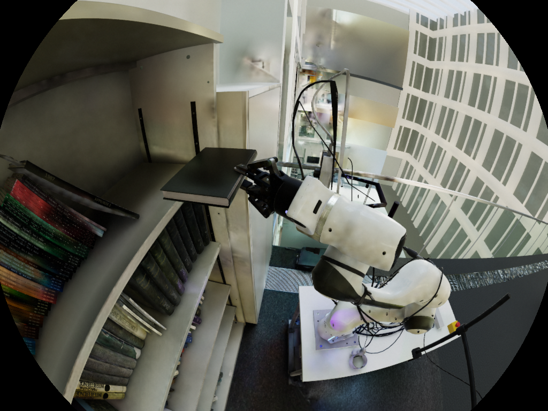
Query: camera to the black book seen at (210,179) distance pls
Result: approximately 14.9 in
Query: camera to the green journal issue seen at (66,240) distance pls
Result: approximately 8.8 in
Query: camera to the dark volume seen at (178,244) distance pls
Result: approximately 24.0 in
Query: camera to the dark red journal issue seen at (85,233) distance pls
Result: approximately 11.0 in
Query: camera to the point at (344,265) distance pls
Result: approximately 12.6 in
